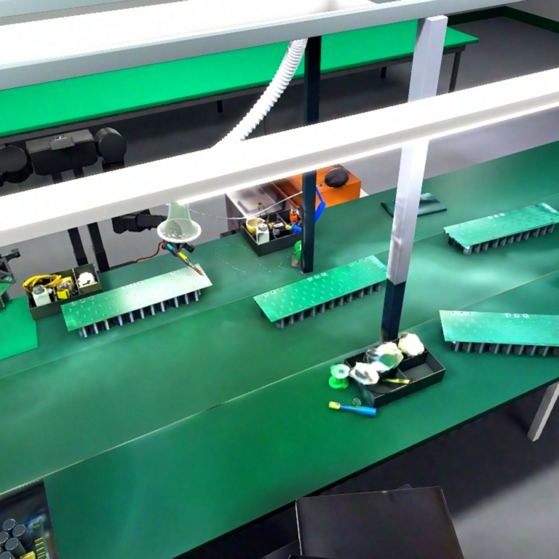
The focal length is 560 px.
Prompt: How much farther into the scene does the black upright post seen at (311, 218) lie than the extraction hose seen at (284, 73)?
A. 0.26m
B. 0.14m
C. 0.46m
D. 0.82m
Response: C.

Prompt: I'm trying to figure out if the spot at pixel (82, 59) or the circuit board seen at (176, 284) is closer to the camera. Which?
A. the spot at pixel (82, 59)
B. the circuit board seen at (176, 284)
Response: A.

Prompt: Assess if the spot at pixel (180, 14) is at a larger distance from the camera than the spot at pixel (336, 320).
A. Yes
B. No
Response: B.

Prompt: I want to know how far the extraction hose seen at (284, 73) is from the circuit board seen at (176, 284).
A. 1.65m
B. 0.96m
C. 2.84m
Response: B.

Prompt: Along the viewing direction, how far away is the spot at pixel (86, 69)?
A. 1.09m
B. 1.78m
Response: A.

Prompt: Can you estimate how far the black upright post seen at (311, 218) is from the spot at pixel (336, 320)?
A. 0.22m
B. 0.43m
Response: B.

Prompt: Determine whether the spot at pixel (378, 518) is located at a distance greater than 3m from the camera.
A. Yes
B. No
Response: B.

Prompt: Which is more close to camera, the spot at pixel (509, 278) or the spot at pixel (326, 550)?
A. the spot at pixel (326, 550)
B. the spot at pixel (509, 278)
Response: A.

